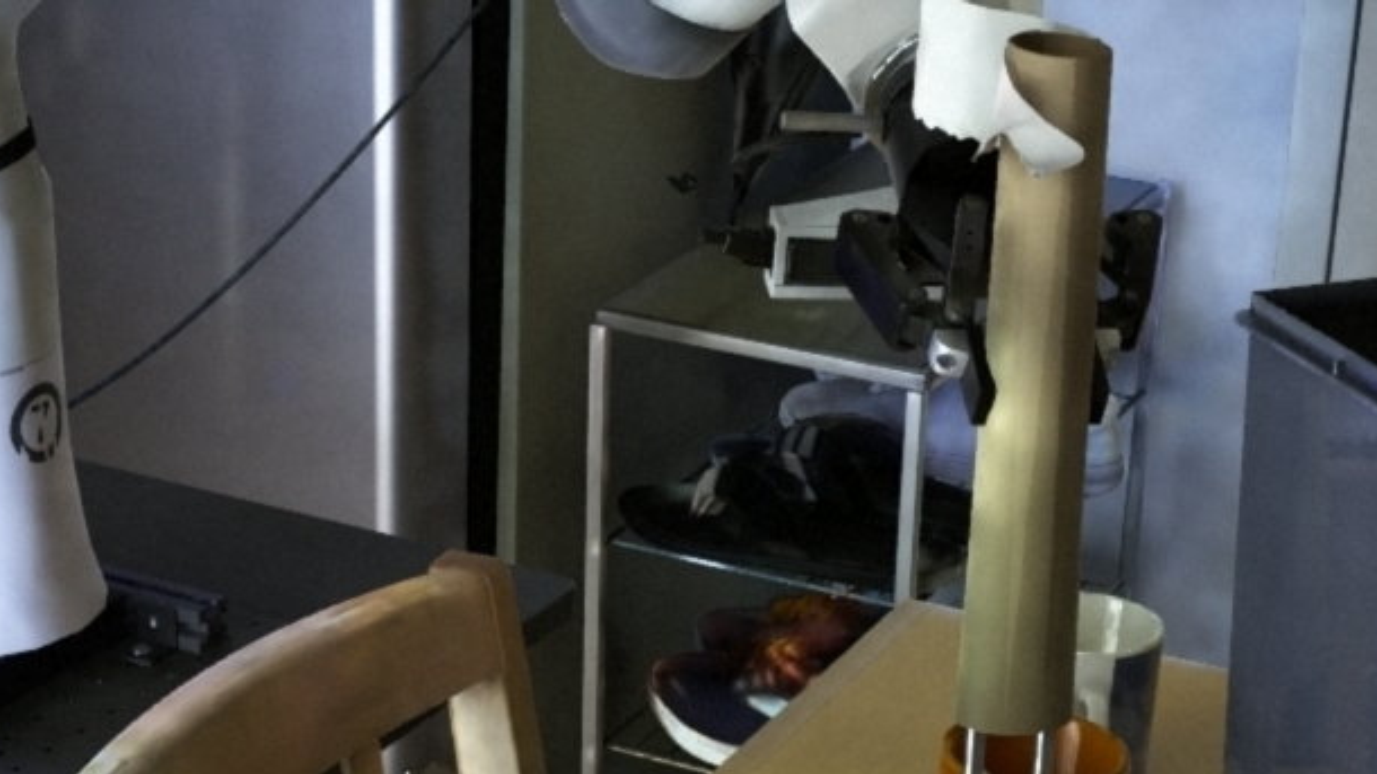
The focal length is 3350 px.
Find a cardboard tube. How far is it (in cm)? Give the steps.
Location: (983, 95)
Endpoints: (972, 730), (1017, 13)
Apparent span = √((1017 - 972)² + (730 - 13)²) = 718 px
True span ≈ 28.8 cm
Distance = focal length × true span / apparent span = 3350 × 28.8 / 718 = 134.4 cm
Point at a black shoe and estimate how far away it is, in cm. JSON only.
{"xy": [712, 517], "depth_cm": 288.5}
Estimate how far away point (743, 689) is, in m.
2.91
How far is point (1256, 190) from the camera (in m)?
3.18
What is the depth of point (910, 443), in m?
2.70
